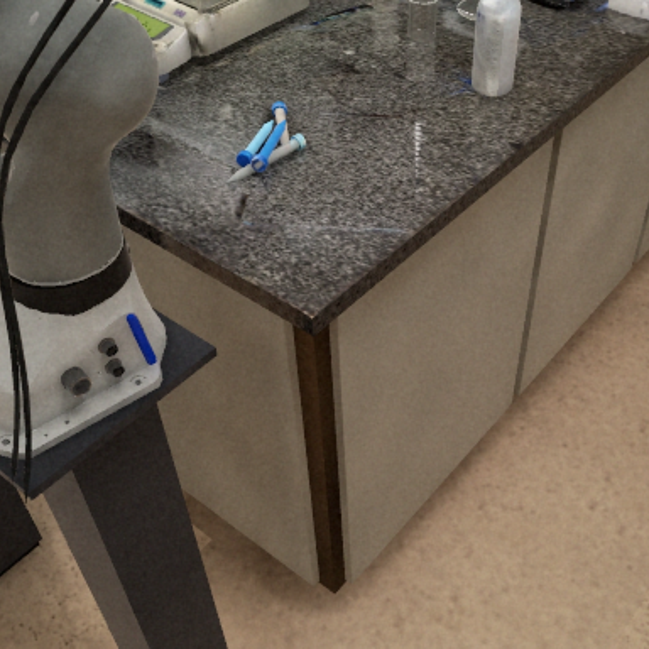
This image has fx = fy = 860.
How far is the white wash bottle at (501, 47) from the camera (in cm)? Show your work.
Real size ≈ 6.6 cm
Endpoints: (473, 46), (517, 49)
Size in the image = √((517 − 473)² + (49 − 46)²) = 44 px
Depth = focal length × real size / size in the image = 860 × 6.6 / 44 = 129.0 cm
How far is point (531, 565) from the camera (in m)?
1.820
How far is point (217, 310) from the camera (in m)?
1.236
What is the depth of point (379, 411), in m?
1.384
